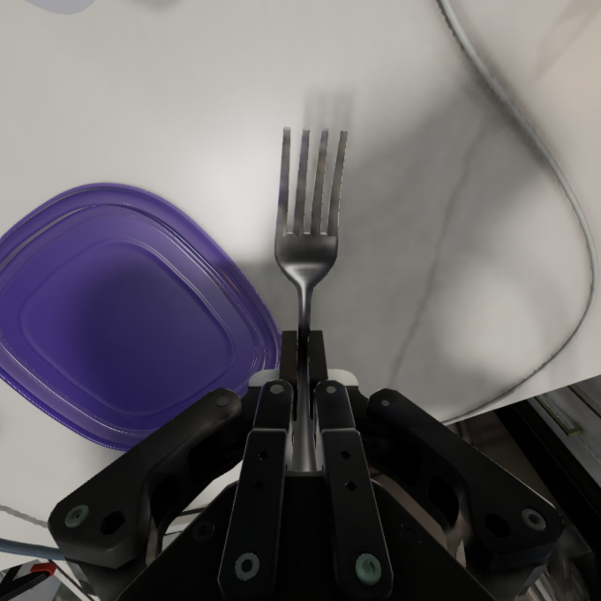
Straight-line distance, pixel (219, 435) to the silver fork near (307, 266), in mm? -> Straight line: 74 millimeters.
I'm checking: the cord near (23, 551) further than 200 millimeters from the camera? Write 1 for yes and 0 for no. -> 1
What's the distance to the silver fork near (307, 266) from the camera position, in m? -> Maybe 0.150 meters.
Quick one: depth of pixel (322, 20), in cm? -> About 14.9 centimeters.
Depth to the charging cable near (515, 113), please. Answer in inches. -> 6.3 inches.
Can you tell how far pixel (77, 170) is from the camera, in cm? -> About 17.6 centimeters from the camera.
